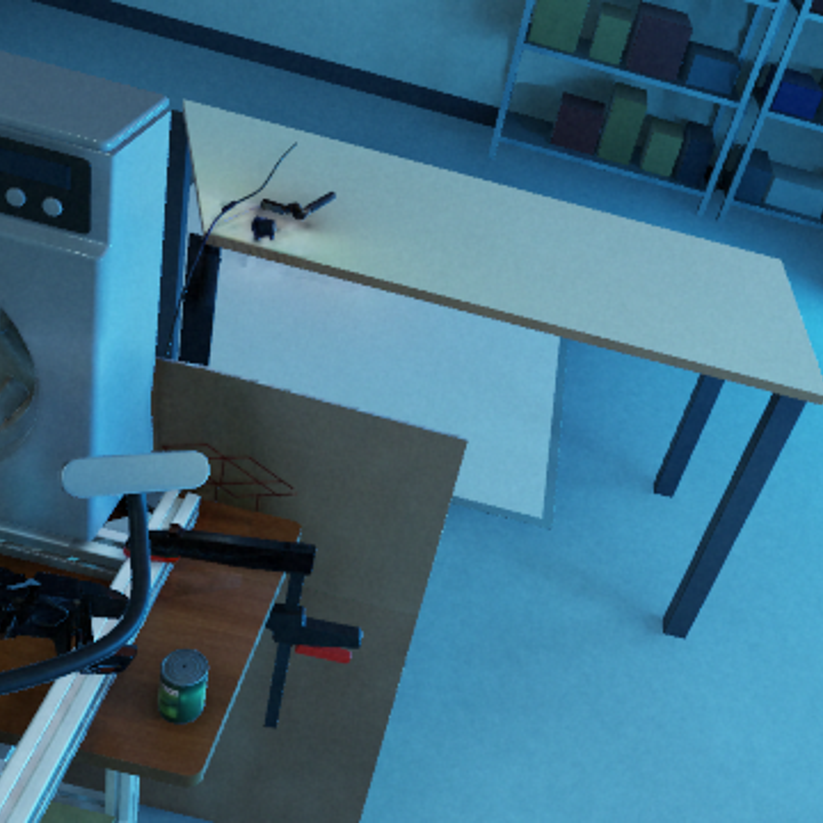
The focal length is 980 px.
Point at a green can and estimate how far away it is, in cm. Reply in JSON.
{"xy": [188, 666], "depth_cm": 93.2}
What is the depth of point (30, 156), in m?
0.829
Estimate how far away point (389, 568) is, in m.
1.288
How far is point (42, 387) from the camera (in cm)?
94.2
